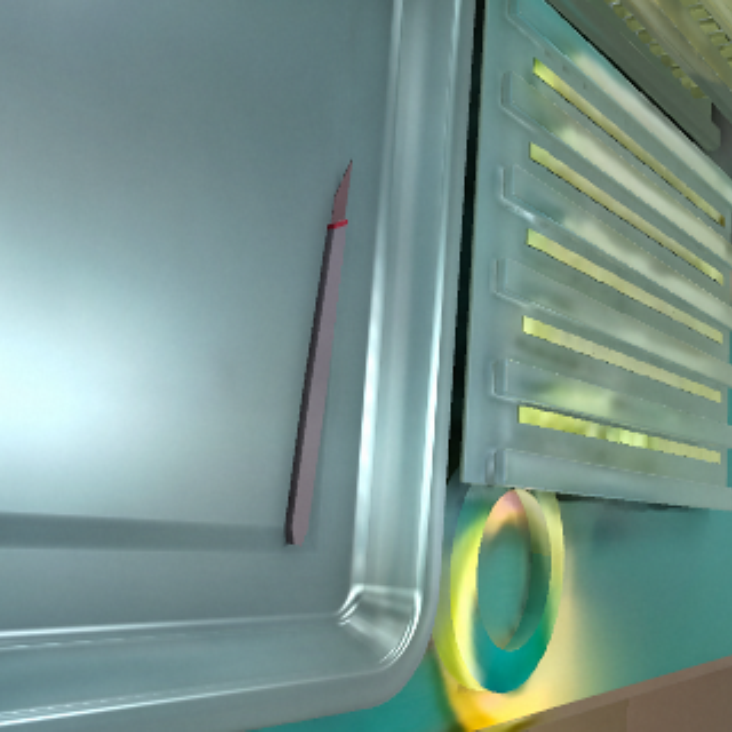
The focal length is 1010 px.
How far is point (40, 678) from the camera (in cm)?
22.8
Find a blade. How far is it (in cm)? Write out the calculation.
Pixel: (316, 369)
Edges: (293, 544), (344, 174)
Size in pixels = sqrt((344 - 293)**2 + (544 - 174)**2) = 373 px
Physical size ~ 12.2 cm
Distance from the camera = focal length * physical size / size in pixels = 1010 * 12.2 / 373 = 33.0 cm
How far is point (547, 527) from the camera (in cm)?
43.5
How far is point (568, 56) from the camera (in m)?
0.439
